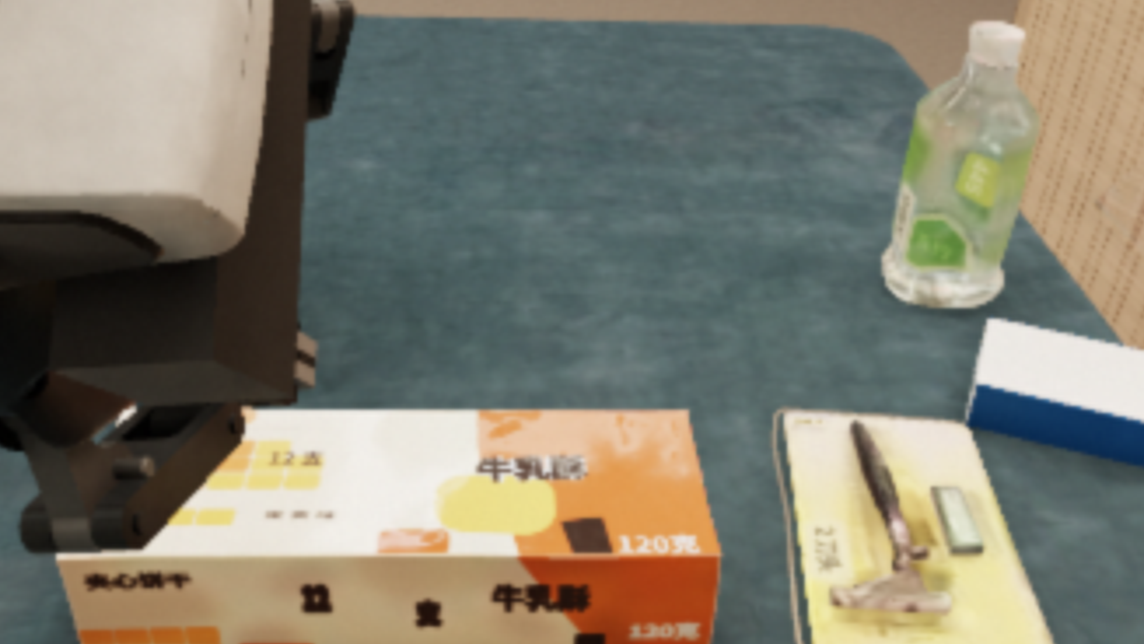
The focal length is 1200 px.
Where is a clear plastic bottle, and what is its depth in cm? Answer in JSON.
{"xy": [949, 208], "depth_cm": 63.7}
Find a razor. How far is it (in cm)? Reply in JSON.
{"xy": [907, 484], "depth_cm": 53.9}
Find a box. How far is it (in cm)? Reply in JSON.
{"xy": [439, 516], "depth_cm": 43.3}
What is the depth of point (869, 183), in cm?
80.8
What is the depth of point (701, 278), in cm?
69.0
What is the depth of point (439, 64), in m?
0.943
